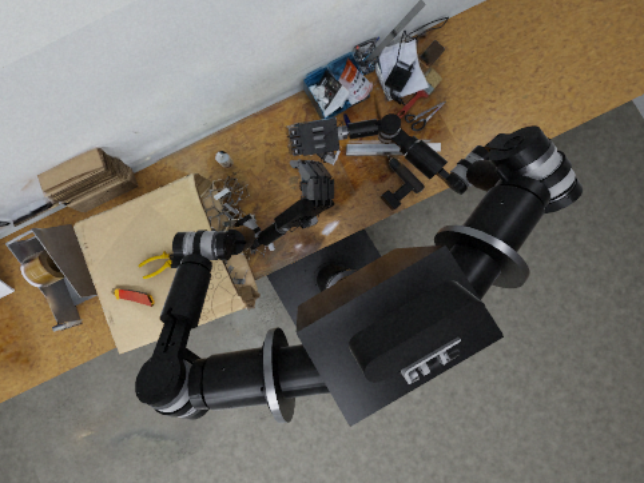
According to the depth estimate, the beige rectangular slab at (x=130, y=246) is ninety-two centimetres from the camera.
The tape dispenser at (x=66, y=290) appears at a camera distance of one hundred fifteen centimetres.
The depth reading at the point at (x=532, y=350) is two hundred eleven centimetres.
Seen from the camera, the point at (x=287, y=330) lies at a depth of two hundred one centimetres.
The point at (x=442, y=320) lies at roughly thirty-six centimetres from the camera.
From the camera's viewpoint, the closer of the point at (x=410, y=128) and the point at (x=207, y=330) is the point at (x=410, y=128).
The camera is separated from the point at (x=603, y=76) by one hundred thirty-five centimetres.
